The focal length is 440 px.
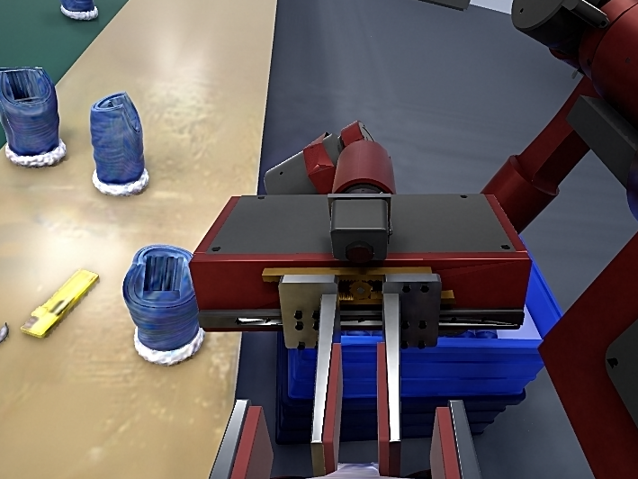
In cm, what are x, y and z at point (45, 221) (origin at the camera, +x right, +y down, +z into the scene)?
(-36.0, -2.7, 64.1)

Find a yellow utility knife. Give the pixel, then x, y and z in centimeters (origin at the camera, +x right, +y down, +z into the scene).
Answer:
(42, 315), at (-29.8, 8.0, 53.4)

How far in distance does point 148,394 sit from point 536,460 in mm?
1334

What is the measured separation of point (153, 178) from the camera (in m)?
0.74

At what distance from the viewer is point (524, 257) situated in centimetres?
19.5

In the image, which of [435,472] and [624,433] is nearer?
[435,472]

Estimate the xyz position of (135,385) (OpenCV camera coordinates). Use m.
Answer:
(-0.189, 0.151, 0.507)

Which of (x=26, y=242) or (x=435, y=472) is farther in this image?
(x=26, y=242)

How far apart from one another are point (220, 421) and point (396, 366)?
385mm

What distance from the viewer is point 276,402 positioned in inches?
54.11

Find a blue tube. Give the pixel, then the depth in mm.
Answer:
[107,123], 610 mm

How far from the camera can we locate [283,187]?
398 mm

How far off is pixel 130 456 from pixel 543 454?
54.12 inches

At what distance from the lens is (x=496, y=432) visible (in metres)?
1.41

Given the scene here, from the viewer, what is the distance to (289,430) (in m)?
1.24

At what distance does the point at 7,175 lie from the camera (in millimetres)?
689

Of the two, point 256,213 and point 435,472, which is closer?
point 435,472

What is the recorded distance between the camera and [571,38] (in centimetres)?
35.1

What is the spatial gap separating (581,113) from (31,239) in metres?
0.65
